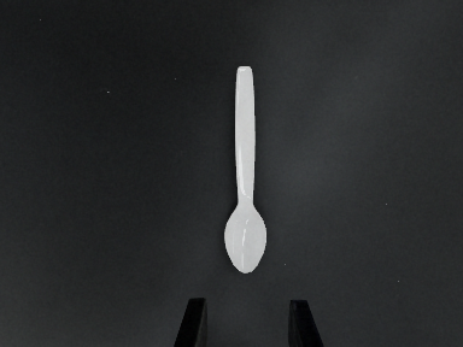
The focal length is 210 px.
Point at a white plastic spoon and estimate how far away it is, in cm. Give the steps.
Pixel: (239, 240)
Opposite edges: (245, 66), (245, 273)
Size in pixels = 273 - 66 = 207 px
True size ≈ 14.8 cm
Depth = focal length * true size / size in pixels = 210 * 14.8 / 207 = 15.0 cm
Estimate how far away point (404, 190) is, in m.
0.15
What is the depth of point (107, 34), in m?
0.13
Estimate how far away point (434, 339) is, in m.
0.20
